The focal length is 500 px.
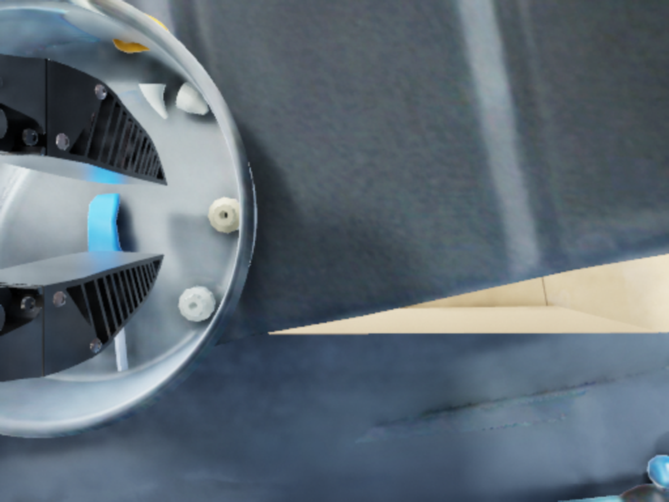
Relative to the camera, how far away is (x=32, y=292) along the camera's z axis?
11.7 centimetres

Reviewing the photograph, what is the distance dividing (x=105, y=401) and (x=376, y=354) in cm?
16.5

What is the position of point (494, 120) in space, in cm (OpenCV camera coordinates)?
(6.7, -5.5, 21.0)

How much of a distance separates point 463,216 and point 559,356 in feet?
0.49

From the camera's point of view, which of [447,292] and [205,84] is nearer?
[205,84]

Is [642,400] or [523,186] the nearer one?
[523,186]

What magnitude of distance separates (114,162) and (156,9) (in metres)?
0.10

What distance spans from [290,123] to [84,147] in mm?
97

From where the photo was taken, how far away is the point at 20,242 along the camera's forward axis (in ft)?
0.71

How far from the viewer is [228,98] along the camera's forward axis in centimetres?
21.1

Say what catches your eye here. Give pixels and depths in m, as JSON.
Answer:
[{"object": "small cream nut", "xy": [216, 215], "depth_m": 0.203}]

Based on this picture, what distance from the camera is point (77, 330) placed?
13.2cm

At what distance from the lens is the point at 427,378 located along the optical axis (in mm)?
313

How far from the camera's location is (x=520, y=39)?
206 mm

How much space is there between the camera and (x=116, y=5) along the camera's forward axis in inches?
6.61

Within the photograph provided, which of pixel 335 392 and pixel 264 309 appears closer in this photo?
pixel 264 309

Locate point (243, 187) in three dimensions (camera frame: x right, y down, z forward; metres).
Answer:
(-0.031, -0.022, 0.172)

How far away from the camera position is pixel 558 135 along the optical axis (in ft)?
0.69
